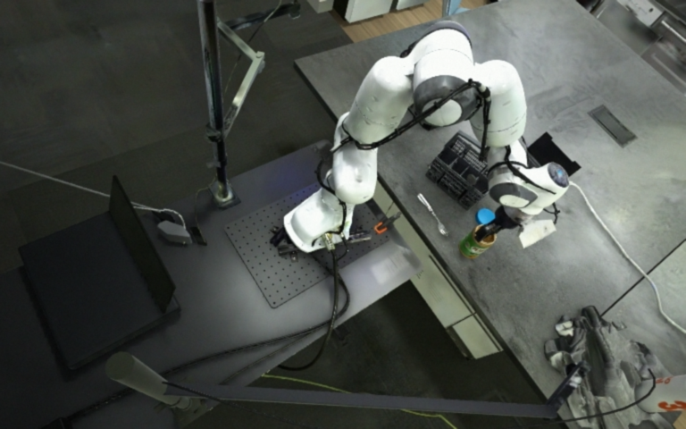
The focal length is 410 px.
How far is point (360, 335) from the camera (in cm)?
218.7
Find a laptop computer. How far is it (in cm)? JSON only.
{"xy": [111, 273], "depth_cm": 109.0}
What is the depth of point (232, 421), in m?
1.884
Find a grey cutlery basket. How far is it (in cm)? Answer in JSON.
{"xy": [450, 168], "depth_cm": 143.4}
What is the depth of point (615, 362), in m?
1.298
